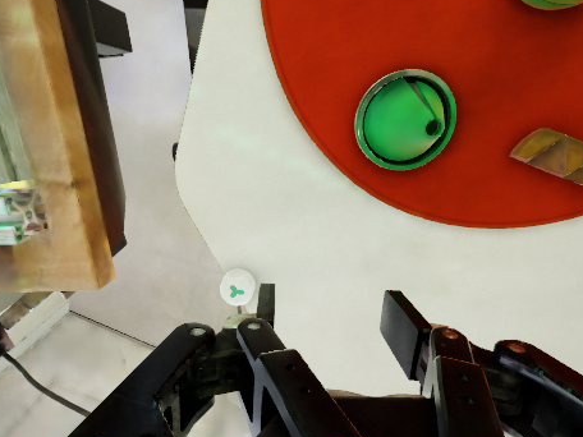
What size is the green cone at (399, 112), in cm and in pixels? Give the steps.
Actual span ≈ 7.0 cm
Opposite edges: (372, 85), (439, 153)
Span in the image = √((439 − 372)² + (153 − 85)²) = 95 px
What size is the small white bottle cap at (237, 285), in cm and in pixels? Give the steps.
Actual span ≈ 3.3 cm
Opposite edges: (237, 268), (237, 305)
Span in the image = 305 − 268 = 37 px
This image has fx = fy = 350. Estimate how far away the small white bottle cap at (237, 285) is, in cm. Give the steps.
Depth = focal length × actual span ÷ span in the image = 350 × 3.3 ÷ 37 = 31.2 cm
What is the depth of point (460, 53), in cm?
24.6
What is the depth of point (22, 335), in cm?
101.3
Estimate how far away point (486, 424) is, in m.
0.076
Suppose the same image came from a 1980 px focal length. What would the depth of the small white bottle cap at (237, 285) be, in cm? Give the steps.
Depth = focal length × actual span ÷ span in the image = 1980 × 3.3 ÷ 37 = 176.6 cm
